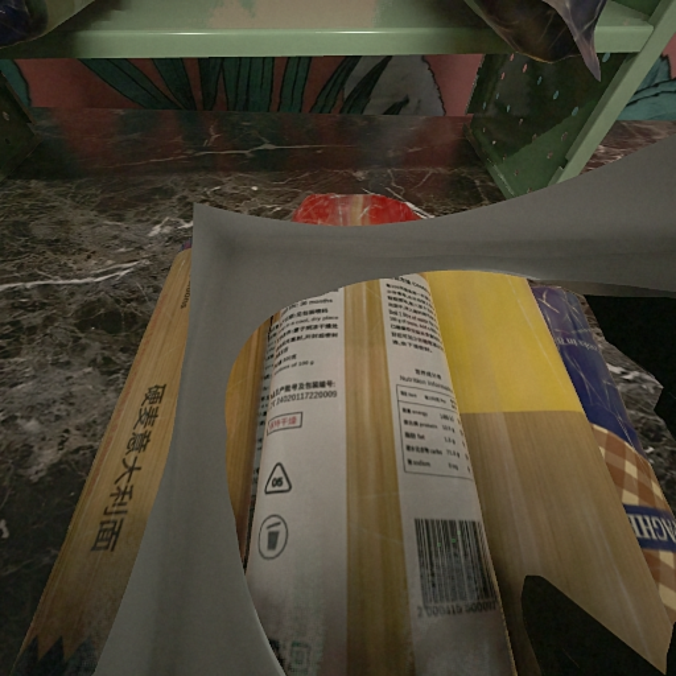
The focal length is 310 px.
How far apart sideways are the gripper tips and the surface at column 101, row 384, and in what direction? Left by 14.7 cm.
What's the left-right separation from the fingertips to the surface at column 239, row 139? Left by 11.9 cm.
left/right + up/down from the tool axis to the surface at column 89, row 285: Left by 18.9 cm and up by 8.0 cm.
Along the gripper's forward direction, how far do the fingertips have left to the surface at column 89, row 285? 15.8 cm.
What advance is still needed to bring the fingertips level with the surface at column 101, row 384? 10.0 cm.
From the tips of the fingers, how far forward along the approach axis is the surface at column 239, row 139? 32.3 cm.
